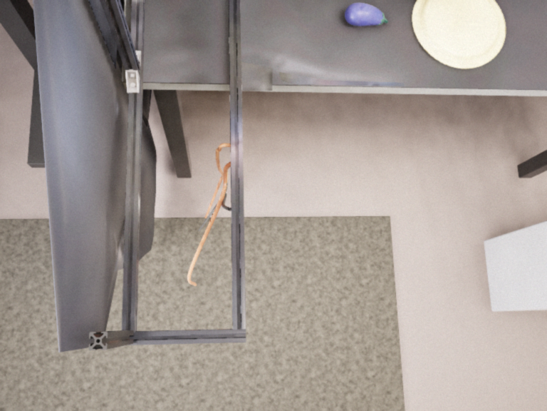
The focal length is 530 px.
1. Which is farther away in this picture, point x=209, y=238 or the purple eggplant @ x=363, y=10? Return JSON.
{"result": "point x=209, y=238"}
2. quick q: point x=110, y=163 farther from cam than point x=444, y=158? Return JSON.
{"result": false}
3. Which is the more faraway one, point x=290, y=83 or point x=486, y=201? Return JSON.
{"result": "point x=486, y=201"}
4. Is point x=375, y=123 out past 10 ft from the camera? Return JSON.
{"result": false}
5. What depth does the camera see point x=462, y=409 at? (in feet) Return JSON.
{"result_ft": 5.1}
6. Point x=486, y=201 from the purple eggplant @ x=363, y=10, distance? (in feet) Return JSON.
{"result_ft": 3.3}
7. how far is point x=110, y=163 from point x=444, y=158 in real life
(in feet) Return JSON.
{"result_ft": 3.9}
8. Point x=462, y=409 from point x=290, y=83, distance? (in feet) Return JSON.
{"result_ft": 3.8}
